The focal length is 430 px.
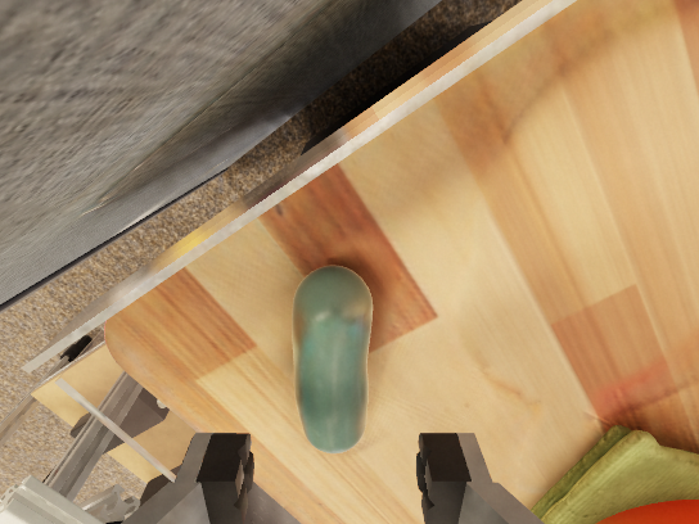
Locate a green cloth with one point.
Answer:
[631,457]

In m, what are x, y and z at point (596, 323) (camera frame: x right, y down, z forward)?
(0.085, 0.022, 0.149)

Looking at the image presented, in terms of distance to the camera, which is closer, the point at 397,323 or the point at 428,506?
the point at 428,506

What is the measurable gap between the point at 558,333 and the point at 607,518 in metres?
0.090

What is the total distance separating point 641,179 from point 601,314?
46 mm

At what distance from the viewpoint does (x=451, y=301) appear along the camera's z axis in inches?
5.68

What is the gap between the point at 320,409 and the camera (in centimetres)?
13.1

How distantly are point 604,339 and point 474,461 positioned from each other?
0.079 meters

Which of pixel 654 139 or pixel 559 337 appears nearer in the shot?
pixel 654 139

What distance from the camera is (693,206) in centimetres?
13.2

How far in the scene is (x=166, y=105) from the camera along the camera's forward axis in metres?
0.106

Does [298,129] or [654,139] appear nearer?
[654,139]

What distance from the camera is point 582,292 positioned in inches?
5.65

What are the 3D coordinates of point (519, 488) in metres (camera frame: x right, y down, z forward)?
(0.075, 0.100, 0.184)

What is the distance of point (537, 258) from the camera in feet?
0.454

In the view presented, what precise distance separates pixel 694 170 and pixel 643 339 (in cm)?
5.9

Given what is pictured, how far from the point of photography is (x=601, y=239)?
13.6 cm

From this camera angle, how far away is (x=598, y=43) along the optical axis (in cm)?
11.3
